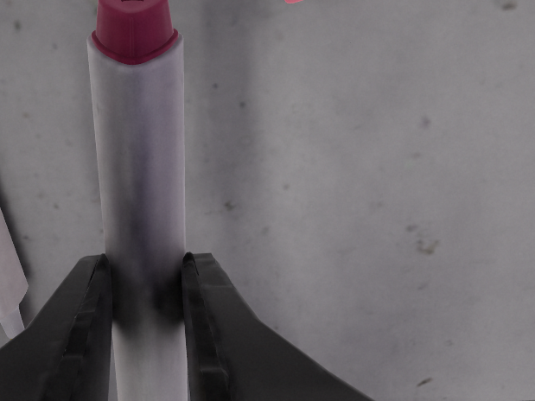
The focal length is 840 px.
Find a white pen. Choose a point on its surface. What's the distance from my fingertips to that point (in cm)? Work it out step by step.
Where the fingertips would meet: pixel (144, 248), depth ≈ 14.3 cm
White pen: pixel (144, 359), depth ≈ 14.5 cm
Ahead = object depth - fingertip depth = 14.5 - 14.3 = 0.2 cm
Right of the fingertips ≈ 0.0 cm
Down from the fingertips ≈ 1.9 cm
Straight-line distance = √(ahead² + right² + down²) = √(0.2² + 0.0² + 1.9²) = 1.9 cm
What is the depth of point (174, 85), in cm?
12.5
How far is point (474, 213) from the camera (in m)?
0.228
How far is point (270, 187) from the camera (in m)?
0.214
